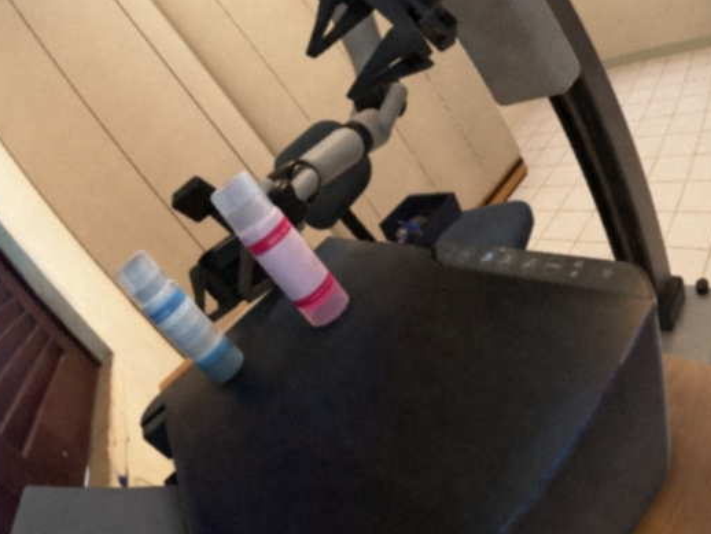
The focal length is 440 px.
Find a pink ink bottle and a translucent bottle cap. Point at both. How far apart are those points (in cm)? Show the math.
Pink ink bottle: pixel (310, 284), depth ~ 32.9 cm
Translucent bottle cap: pixel (240, 192), depth ~ 30.7 cm
Difference across the image ~ 8.2 cm
Depth difference = 32.9 - 30.7 = 2.2 cm
Total distance = sqrt(difference across the image**2 + depth difference**2) = sqrt(8.2**2 + 2.2**2) = 8.5 cm
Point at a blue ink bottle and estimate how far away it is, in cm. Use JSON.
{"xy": [192, 332], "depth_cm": 35.3}
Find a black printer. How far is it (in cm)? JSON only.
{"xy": [423, 488], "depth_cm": 16.7}
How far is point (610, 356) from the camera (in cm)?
15.5
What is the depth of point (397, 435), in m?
0.204
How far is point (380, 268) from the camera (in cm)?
36.3
